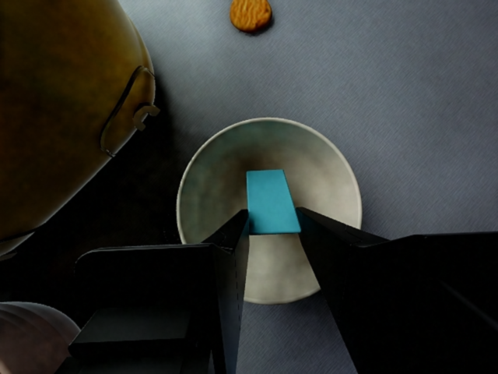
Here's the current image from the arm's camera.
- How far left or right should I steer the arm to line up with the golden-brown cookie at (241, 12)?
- 1.7 cm to the left
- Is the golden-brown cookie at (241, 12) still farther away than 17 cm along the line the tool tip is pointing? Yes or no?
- No
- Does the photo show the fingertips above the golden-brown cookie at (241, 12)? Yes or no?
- No
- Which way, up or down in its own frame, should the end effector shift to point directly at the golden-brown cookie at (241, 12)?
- Up
